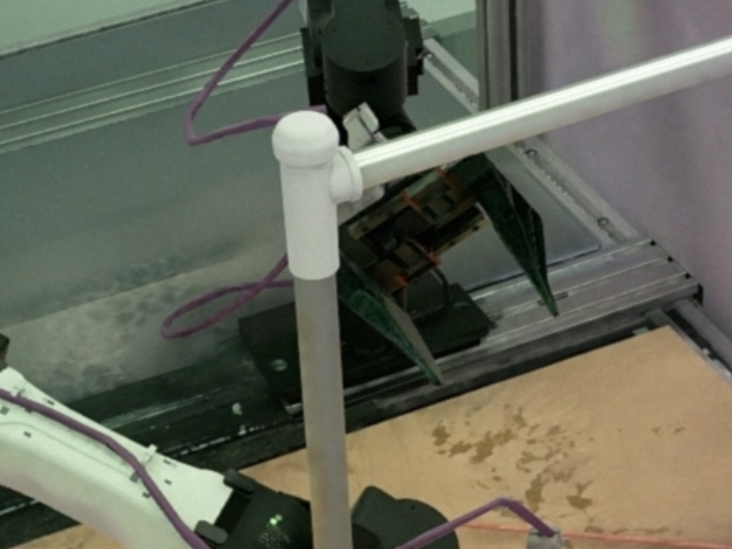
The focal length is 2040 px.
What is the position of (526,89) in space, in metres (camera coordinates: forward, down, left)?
(2.011, -0.182, -0.158)

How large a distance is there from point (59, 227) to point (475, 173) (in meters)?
0.722

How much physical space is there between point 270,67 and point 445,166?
859 millimetres

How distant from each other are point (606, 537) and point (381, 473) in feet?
0.654

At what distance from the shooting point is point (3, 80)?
2.197 metres

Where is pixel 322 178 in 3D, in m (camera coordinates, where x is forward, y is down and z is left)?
(0.956, -0.045, 0.021)

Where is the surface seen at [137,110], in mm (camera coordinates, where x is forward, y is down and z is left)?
(2127, -171, 238)

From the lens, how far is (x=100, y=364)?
177.0 centimetres

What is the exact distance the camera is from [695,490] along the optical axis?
5.236 ft

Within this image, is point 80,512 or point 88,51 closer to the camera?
point 80,512

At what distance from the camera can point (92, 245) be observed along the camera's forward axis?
6.311 feet

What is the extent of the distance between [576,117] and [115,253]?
37.87 inches

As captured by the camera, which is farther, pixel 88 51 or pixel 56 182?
pixel 88 51

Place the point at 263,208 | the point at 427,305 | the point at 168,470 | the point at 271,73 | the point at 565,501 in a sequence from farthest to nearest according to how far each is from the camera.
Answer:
1. the point at 271,73
2. the point at 263,208
3. the point at 427,305
4. the point at 565,501
5. the point at 168,470

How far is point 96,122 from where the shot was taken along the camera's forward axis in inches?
82.98

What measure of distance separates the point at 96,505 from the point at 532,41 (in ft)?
2.801

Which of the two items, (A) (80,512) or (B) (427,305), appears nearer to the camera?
(A) (80,512)

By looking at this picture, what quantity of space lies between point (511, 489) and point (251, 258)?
402mm

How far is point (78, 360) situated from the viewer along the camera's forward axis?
1777 millimetres

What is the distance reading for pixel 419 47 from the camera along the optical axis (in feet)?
4.792

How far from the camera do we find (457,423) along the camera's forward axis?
66.20 inches

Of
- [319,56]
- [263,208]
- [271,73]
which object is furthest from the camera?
[271,73]

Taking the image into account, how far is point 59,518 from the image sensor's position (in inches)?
63.40
